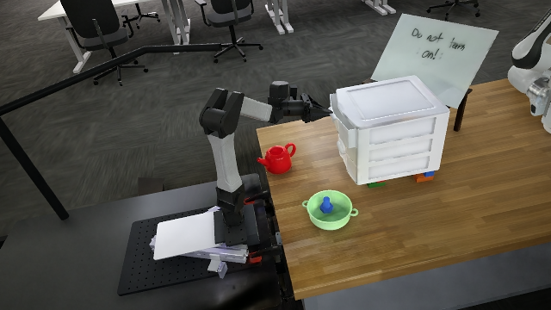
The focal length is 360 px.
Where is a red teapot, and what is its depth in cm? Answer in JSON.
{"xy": [275, 163], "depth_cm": 145.6}
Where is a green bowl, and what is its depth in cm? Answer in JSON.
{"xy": [341, 213], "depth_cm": 128.4}
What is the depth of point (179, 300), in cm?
108.4
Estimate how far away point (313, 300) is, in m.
1.232
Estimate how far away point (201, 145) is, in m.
3.004
